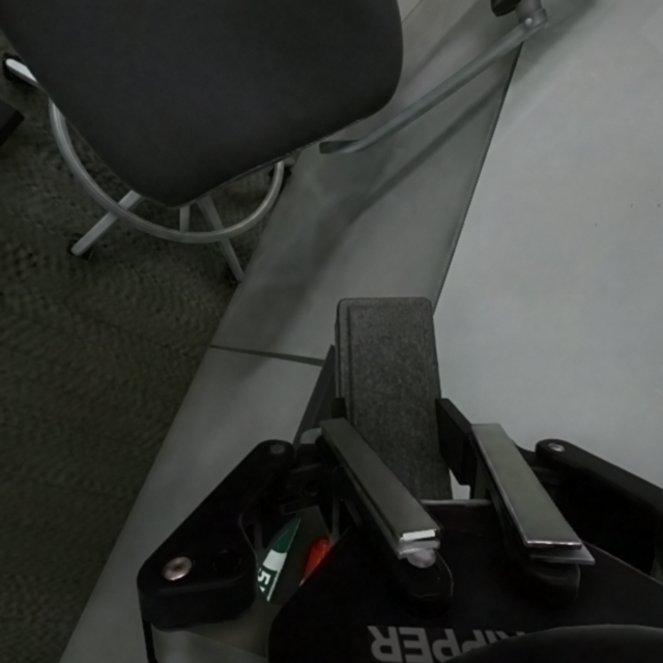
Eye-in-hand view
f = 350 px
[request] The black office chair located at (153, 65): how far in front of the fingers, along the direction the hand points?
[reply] 0.243 m
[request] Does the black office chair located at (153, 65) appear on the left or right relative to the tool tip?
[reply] left
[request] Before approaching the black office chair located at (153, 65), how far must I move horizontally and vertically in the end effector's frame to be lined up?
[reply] left by 0.199 m, up by 0.263 m
